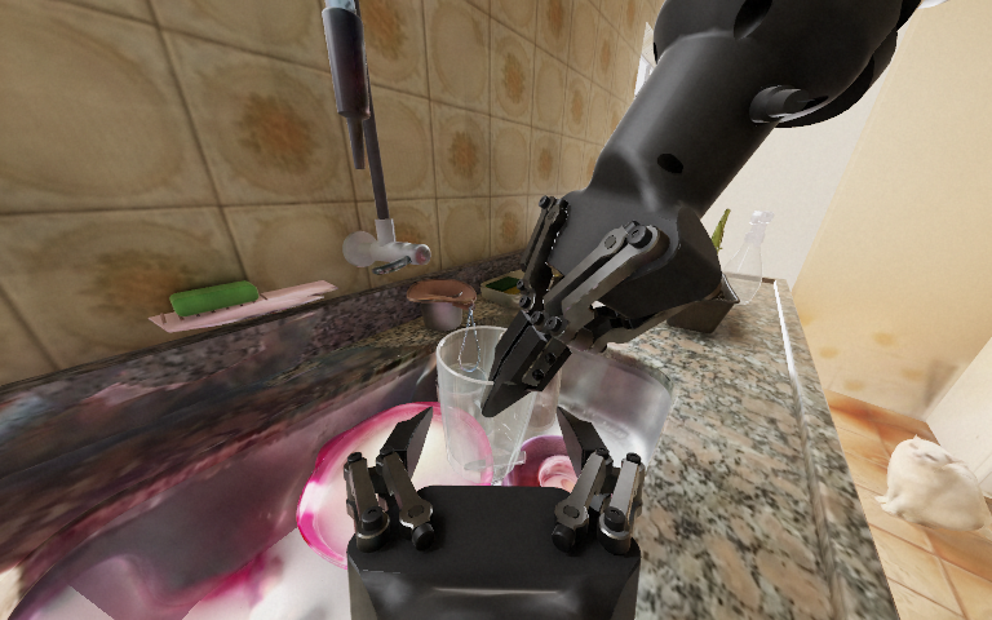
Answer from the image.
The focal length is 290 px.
Input: The surface at (297,244) left of the gripper?
Output: yes
Input: The surface at (23,258) left of the gripper?
Output: yes
Input: The surface at (291,277) left of the gripper?
Output: yes
